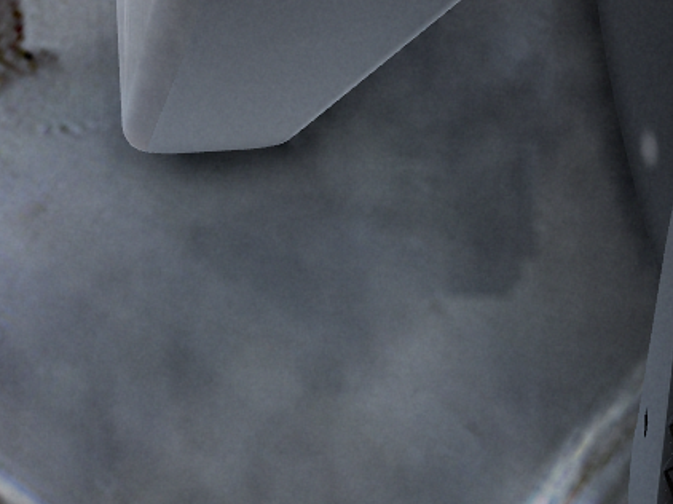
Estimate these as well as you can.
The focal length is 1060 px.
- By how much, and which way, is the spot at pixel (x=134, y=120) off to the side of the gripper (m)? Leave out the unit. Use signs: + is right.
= -0.007
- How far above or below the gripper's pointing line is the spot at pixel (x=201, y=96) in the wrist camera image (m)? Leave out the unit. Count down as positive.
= -0.023
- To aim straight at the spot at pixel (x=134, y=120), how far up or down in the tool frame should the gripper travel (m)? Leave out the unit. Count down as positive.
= -0.017
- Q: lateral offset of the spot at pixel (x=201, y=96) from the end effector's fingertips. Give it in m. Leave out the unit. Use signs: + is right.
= 0.001
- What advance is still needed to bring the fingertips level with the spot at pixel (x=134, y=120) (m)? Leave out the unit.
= 0.042
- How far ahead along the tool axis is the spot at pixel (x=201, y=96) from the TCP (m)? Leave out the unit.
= 0.027
